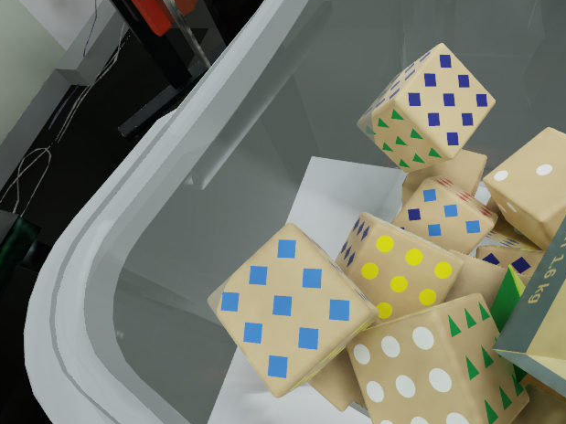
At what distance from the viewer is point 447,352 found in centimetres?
16.1

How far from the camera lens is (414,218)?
0.286 m

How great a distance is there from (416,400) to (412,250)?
7.8 cm

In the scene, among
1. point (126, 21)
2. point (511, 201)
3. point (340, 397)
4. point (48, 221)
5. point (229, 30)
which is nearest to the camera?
point (340, 397)

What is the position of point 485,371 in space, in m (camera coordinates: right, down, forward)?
(0.089, 0.070, 0.170)

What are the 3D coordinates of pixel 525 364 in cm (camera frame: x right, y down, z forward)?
(9.3, 5.8, 14.8)

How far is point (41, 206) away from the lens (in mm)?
1536

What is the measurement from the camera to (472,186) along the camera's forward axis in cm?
31.7

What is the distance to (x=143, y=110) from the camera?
1.468 meters

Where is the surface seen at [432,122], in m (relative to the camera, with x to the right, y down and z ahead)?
(0.093, -0.055, 0.242)

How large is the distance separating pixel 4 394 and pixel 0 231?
1.082 meters

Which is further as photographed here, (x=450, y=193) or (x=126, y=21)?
(x=126, y=21)

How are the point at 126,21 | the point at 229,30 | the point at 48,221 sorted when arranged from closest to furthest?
1. the point at 229,30
2. the point at 126,21
3. the point at 48,221

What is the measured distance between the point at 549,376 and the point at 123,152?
1614 millimetres

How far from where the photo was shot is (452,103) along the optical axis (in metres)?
0.246

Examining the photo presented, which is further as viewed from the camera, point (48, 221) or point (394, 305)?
point (48, 221)

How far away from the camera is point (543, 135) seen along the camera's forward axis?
25.4 centimetres

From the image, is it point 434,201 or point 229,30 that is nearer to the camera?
point 434,201

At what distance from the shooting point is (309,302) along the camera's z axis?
0.552 ft

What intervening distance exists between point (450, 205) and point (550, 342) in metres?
0.158

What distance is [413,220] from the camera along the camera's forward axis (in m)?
0.286

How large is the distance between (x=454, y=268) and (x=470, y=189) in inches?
4.87

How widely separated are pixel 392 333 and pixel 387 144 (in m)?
0.147
